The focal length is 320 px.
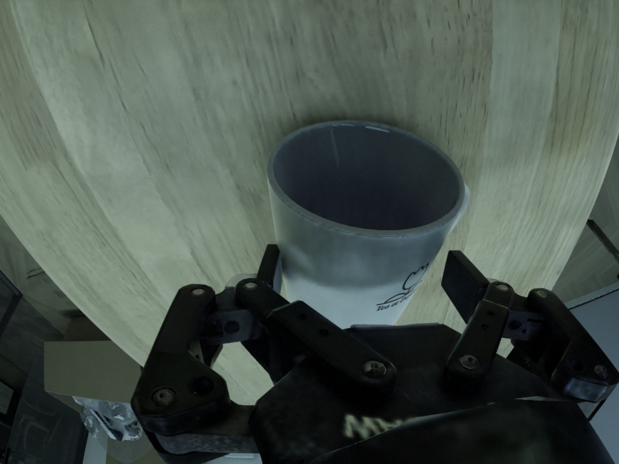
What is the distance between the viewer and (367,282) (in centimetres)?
12.0

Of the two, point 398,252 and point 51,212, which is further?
point 51,212

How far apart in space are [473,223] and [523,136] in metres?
0.073

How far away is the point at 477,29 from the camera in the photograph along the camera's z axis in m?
0.124

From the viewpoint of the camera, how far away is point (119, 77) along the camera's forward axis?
0.133 meters

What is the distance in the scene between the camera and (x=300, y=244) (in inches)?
4.68

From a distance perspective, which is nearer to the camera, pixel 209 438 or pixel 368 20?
pixel 209 438

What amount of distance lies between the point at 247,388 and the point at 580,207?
1.444 ft

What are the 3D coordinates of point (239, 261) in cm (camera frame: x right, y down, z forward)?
(-5.1, 2.2, 22.7)

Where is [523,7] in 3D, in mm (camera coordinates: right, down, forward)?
(113, -119, 112)

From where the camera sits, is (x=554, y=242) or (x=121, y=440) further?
(x=121, y=440)

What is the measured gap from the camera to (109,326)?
0.290 meters

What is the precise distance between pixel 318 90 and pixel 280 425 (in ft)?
0.469

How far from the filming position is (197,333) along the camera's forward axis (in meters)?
0.089

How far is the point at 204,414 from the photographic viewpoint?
0.063 m

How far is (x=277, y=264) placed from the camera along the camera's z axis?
0.134 meters

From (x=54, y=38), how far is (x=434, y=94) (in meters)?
0.210

